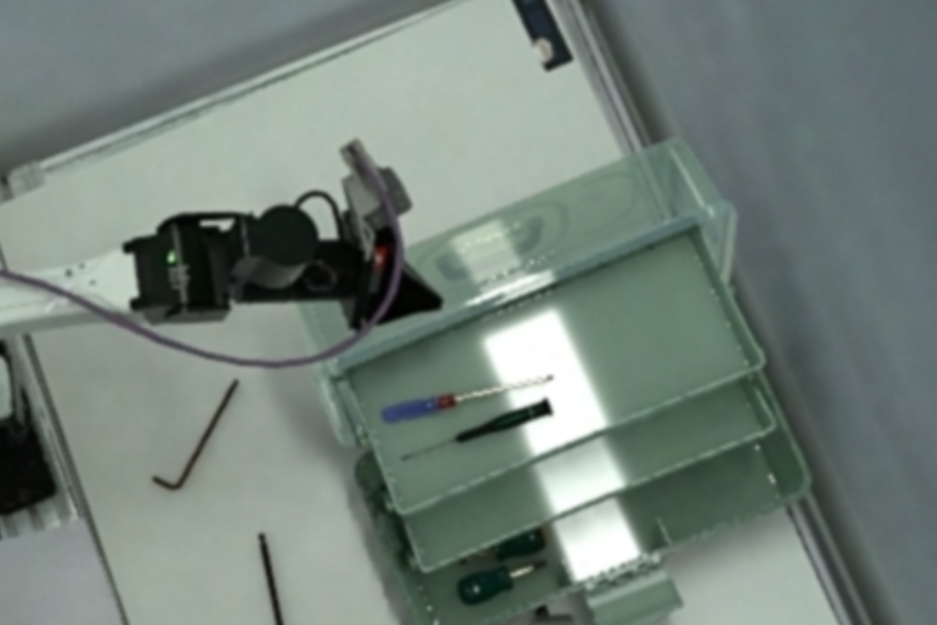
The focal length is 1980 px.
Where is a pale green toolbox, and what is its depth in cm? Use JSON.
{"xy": [563, 266], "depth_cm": 185.0}
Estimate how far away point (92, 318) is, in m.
1.746
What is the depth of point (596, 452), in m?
2.006
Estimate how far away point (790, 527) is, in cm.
210.5
